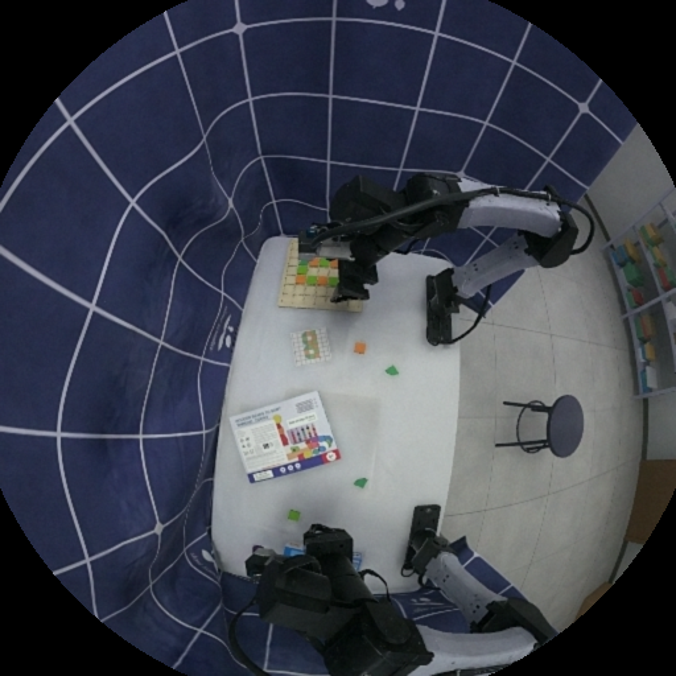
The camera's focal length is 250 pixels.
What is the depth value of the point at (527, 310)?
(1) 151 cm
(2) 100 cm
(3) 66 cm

(1) 151 cm

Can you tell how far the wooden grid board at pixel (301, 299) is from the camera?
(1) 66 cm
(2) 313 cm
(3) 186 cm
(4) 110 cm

(1) 66 cm

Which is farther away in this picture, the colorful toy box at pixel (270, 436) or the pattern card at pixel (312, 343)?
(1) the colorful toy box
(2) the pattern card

(2) the pattern card

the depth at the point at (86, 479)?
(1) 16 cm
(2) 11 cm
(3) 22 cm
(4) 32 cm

(1) 16 cm

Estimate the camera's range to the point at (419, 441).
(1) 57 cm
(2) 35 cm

(1) 57 cm

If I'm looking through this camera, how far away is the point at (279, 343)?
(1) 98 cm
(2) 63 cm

(2) 63 cm

